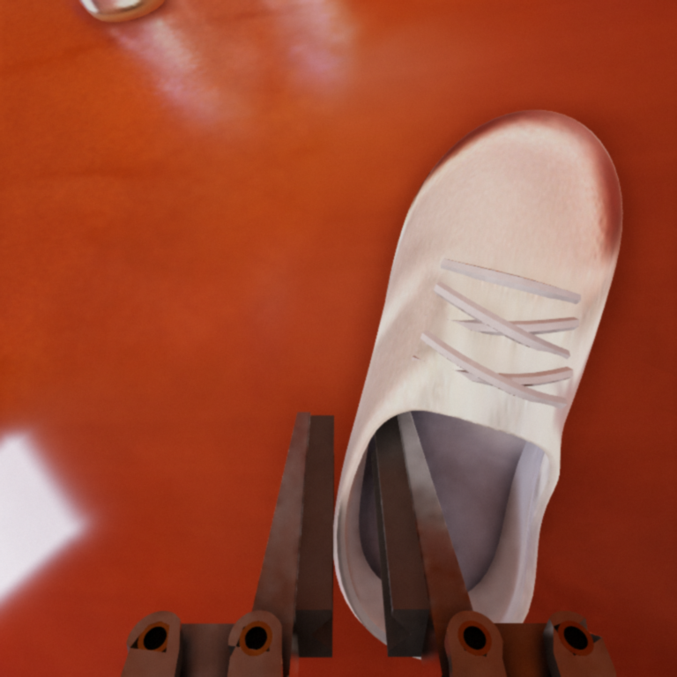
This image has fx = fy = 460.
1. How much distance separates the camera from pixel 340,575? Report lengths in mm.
114
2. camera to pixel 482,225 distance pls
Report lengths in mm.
141
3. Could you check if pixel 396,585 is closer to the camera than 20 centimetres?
Yes.
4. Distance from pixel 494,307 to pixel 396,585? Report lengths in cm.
7.7
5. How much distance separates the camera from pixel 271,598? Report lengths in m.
0.096
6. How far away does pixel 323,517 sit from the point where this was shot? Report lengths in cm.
11.4
